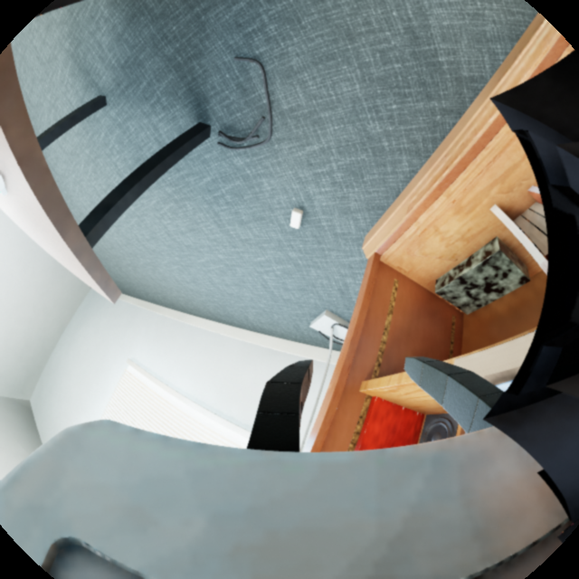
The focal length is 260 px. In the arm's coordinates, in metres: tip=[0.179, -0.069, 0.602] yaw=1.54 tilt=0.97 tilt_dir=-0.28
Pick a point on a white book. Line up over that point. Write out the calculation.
White book: pixel (529, 248)
Going straight down, the gripper lands at: (405, 111)
Offset right in the image ~ 0.235 m
Offset up in the image ~ -0.054 m
Image right, in the arm's axes = (cos(yaw), sin(yaw)) = (cos(1.54), sin(1.54)) = (0.031, 1.000)
Image up, in the arm's axes = (-sin(yaw), cos(yaw)) = (-1.000, 0.031)
Move = offset right * image right + offset up * image up = 0.235 * (0.031, 1.000) + (-0.054) * (-1.000, 0.031) = (0.061, 0.233) m
Target = tip + move = (0.179, -0.069) + (0.061, 0.233) = (0.240, 0.164) m
Distance to move = sqrt(0.061**2 + 0.233**2) = 0.241 m
Lined up before moving (within 0.02 m)? 0.241 >= 0.02, so no
